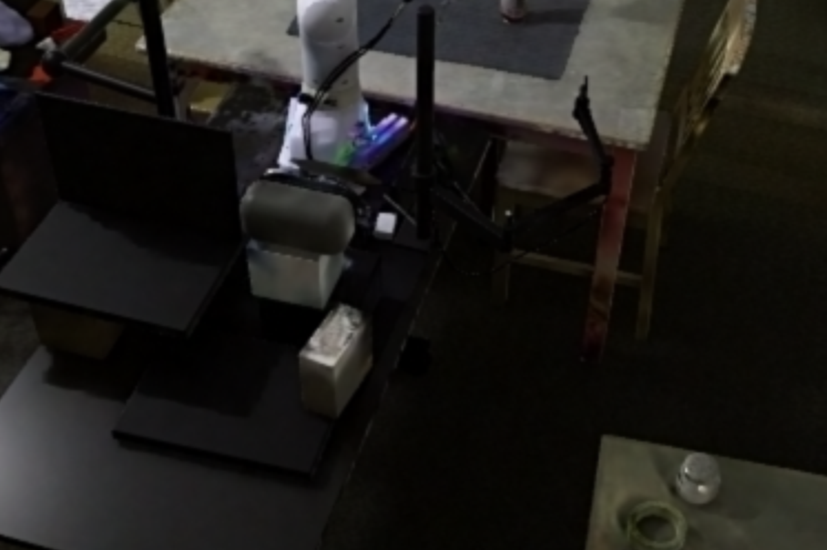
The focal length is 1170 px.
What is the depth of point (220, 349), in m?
2.03
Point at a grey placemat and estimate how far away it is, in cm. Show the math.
Position in the image: (488, 45)
Edges: (445, 9), (578, 34)
Size in pixels = √((578 - 445)² + (34 - 9)²) = 135 px
True size ≈ 33.3 cm
Depth = focal length × true size / size in pixels = 1170 × 33.3 / 135 = 288.6 cm
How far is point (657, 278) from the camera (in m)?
3.29
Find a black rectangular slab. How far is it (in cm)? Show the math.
Position in the image: (216, 418)
Edges: (142, 378), (334, 420)
Size in pixels = √((334 - 142)² + (420 - 378)²) = 197 px
True size ≈ 33.9 cm
Depth = focal length × true size / size in pixels = 1170 × 33.9 / 197 = 201.3 cm
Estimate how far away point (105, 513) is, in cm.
180.4
